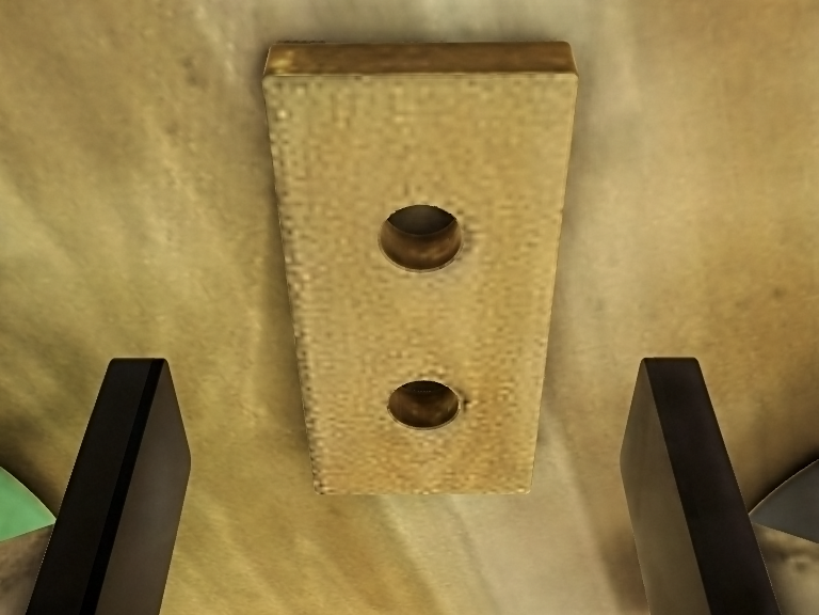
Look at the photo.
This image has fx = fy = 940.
Prompt: Jaw opening for the wooden block at (x=516, y=144)?
Response: About 41 mm.

Prompt: Looking at this photo, what's the depth of the wooden block at (x=516, y=144)?
Response: About 129 mm.

